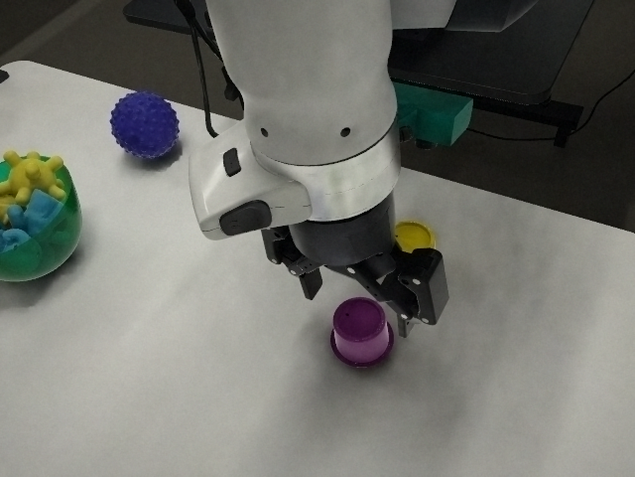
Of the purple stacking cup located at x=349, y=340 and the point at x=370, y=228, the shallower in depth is the point at x=370, y=228.
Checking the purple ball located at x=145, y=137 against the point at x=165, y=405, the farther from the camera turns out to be the purple ball located at x=145, y=137.
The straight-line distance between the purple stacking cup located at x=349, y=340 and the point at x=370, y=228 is 16 cm.
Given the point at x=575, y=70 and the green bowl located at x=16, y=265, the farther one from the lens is the point at x=575, y=70.
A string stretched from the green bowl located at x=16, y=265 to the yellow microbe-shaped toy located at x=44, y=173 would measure 11 cm.
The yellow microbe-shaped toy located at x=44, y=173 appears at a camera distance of 61 cm.
